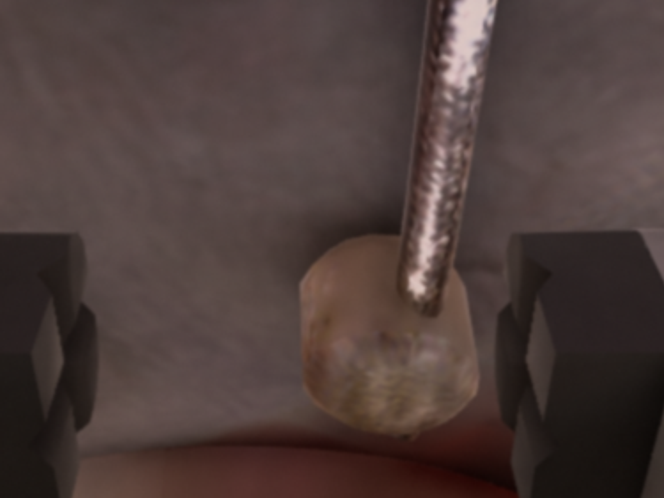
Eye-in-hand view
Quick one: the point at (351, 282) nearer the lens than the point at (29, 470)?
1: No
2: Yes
1
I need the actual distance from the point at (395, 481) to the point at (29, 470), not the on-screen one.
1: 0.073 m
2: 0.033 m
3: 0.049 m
1
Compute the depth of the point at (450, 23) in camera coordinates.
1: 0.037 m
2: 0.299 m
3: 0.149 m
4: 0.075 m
4
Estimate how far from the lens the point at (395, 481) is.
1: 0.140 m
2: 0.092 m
1
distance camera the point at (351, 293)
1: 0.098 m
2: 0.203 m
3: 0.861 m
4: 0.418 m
1
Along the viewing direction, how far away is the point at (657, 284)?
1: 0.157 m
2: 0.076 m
2
